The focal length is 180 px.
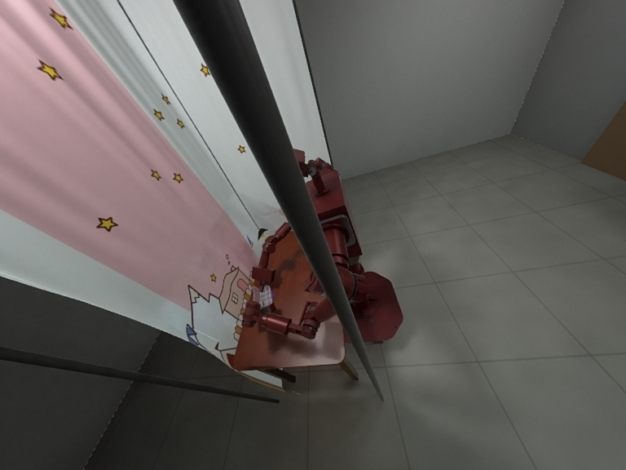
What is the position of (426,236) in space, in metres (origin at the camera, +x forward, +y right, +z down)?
(2.020, 1.269, 0.014)

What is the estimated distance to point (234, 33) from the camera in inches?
2.56

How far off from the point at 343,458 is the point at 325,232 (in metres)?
1.449

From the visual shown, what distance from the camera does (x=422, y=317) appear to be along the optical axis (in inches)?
58.76

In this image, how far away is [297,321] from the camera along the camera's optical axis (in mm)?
1007

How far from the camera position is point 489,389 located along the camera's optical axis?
112.4 centimetres

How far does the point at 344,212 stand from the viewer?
0.667 metres

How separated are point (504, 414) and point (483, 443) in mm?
204

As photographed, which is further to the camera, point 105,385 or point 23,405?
point 105,385

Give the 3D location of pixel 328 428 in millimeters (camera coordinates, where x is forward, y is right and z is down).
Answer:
(1212, 101, 1296)

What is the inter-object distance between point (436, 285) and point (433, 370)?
2.187ft

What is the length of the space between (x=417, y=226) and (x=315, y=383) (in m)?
1.907

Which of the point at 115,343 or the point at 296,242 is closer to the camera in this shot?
the point at 296,242

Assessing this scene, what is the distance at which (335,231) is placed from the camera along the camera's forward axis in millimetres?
651

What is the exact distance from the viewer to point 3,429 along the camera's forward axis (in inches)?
47.01

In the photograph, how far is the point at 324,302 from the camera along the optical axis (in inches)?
25.97

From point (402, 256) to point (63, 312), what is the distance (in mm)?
3116

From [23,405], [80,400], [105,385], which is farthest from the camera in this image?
[105,385]

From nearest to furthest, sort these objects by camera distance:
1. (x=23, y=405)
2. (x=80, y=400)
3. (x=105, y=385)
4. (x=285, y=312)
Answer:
(x=285, y=312) → (x=23, y=405) → (x=80, y=400) → (x=105, y=385)

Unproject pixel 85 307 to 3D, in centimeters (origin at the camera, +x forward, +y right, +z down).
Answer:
(165.1, -207.8, 65.8)

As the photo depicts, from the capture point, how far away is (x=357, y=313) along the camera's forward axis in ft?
4.662

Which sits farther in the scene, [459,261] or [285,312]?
[459,261]

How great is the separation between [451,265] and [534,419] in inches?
40.31
